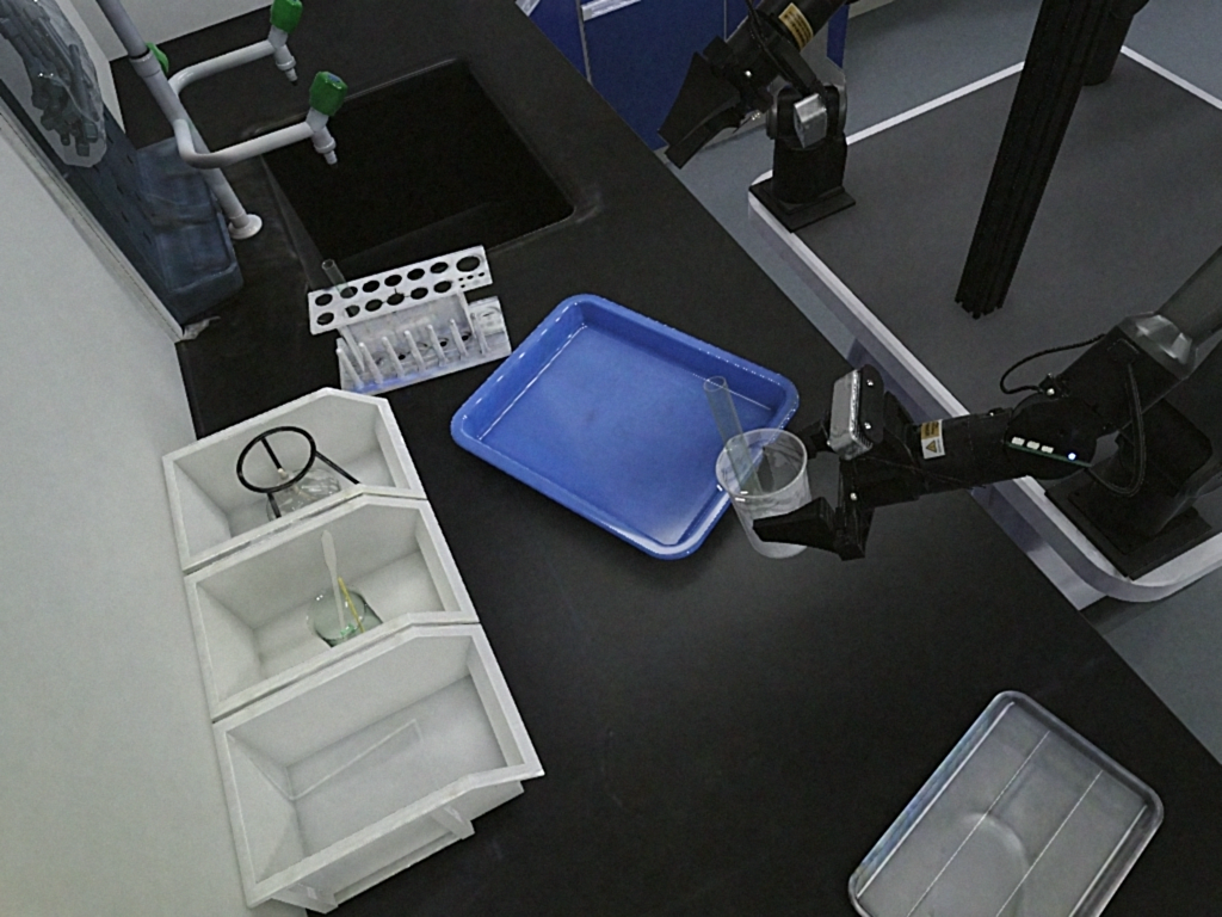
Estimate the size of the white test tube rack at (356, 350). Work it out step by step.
Physical size ≈ 22.4 cm
Opposite edges: (337, 345), (498, 300)
Apparent size = sqrt((498 - 337)^2 + (345 - 300)^2) = 167 px
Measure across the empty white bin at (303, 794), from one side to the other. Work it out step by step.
Physical size ≈ 19.3 cm
Opposite edges: (318, 672), (412, 864)
Apparent size = sqrt((412 - 318)^2 + (864 - 672)^2) = 214 px
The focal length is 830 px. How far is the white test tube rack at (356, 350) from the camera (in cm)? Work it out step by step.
Distance = focal length * physical size / apparent size = 830 * 22.4 / 167 = 111.3 cm
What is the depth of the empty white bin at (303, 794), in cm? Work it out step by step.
Distance = focal length * physical size / apparent size = 830 * 19.3 / 214 = 74.9 cm
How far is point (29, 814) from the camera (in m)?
0.45
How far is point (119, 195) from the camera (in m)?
1.13
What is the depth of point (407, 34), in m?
1.58
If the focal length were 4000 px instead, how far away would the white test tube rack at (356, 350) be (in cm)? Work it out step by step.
Distance = focal length * physical size / apparent size = 4000 * 22.4 / 167 = 536.5 cm
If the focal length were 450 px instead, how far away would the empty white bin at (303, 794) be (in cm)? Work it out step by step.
Distance = focal length * physical size / apparent size = 450 * 19.3 / 214 = 40.6 cm
